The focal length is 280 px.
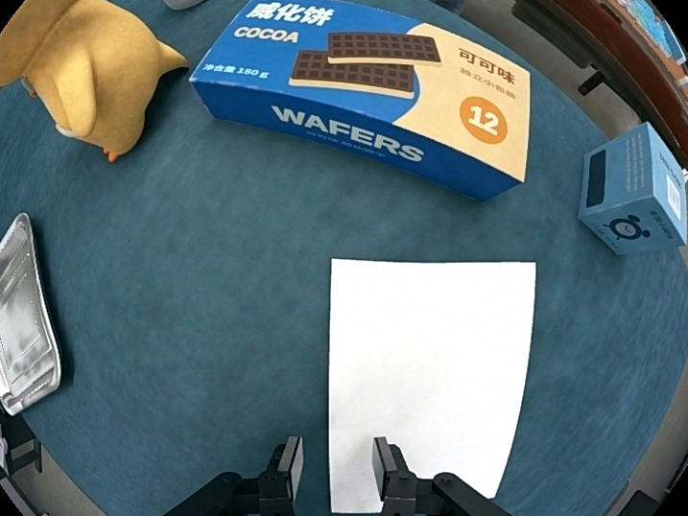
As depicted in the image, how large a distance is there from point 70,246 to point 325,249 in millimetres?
237

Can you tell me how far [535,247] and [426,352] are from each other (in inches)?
4.52

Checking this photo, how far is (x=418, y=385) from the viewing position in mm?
166

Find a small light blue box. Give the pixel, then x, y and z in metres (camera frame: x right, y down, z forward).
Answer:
(628, 178), at (0.211, -0.058, 0.124)

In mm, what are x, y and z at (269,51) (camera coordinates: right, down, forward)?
(-44, -124, 132)

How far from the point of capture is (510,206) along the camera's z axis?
0.179m

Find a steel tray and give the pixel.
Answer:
[20, 270]

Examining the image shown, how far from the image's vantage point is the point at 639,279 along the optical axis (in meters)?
0.180

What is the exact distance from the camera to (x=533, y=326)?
173mm

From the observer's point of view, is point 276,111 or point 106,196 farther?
point 106,196

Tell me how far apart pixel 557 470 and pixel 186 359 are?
1.166 ft

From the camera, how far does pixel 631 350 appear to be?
17.4 centimetres

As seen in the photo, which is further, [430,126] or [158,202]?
[158,202]

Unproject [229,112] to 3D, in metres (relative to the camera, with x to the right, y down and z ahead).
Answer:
(-0.078, -0.100, 0.163)

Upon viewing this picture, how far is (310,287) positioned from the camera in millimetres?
171

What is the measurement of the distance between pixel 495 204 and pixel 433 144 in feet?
0.259

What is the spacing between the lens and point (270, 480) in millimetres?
92

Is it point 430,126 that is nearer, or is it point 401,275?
point 430,126

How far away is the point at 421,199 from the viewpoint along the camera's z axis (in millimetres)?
177
